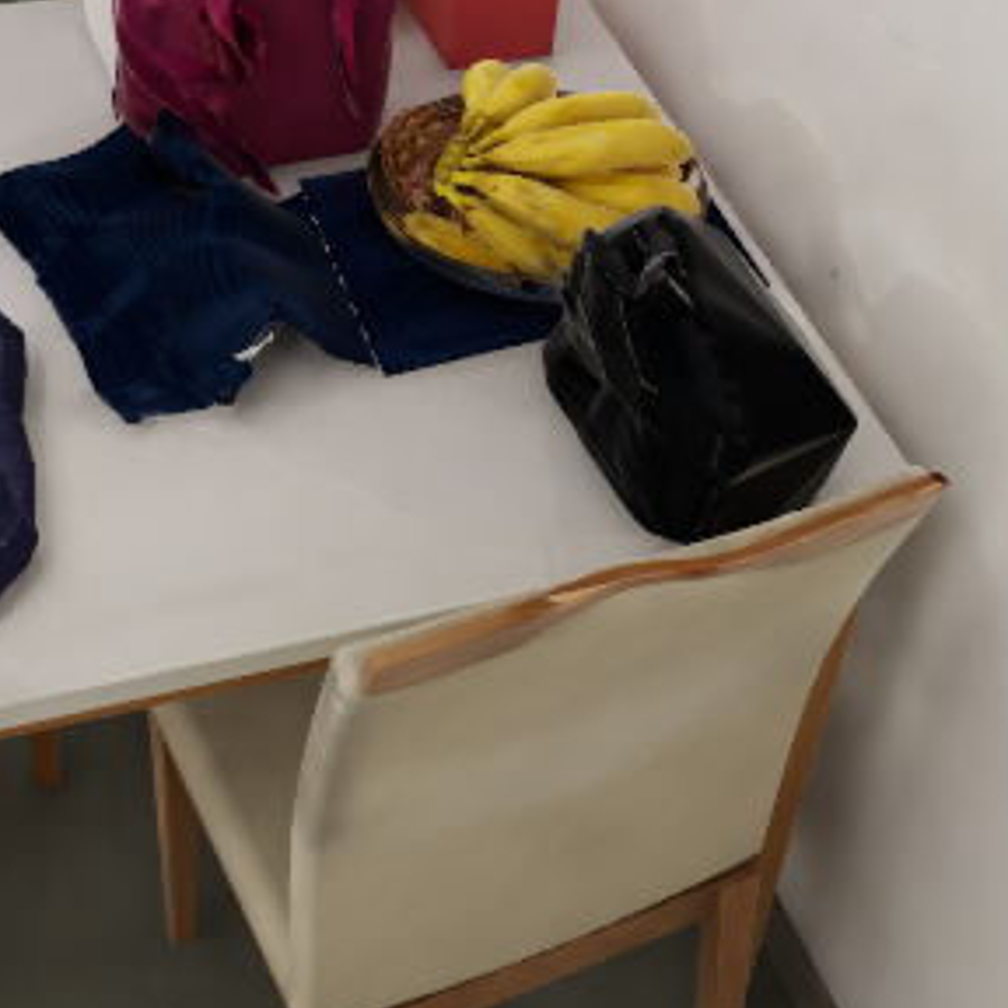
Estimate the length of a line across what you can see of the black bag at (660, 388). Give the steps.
Actual span ≈ 19.2 cm
Edges: (581, 439), (787, 309)
Span in the image = √((787 − 581)² + (439 − 309)²) = 244 px
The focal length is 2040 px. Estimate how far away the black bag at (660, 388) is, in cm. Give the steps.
Distance = focal length × actual span ÷ span in the image = 2040 × 19.2 ÷ 244 = 160.5 cm
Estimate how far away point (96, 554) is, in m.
1.498
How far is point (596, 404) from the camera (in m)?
1.605
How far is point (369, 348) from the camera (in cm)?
168.6
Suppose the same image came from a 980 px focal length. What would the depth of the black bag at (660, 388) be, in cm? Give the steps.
Distance = focal length × actual span ÷ span in the image = 980 × 19.2 ÷ 244 = 77.1 cm
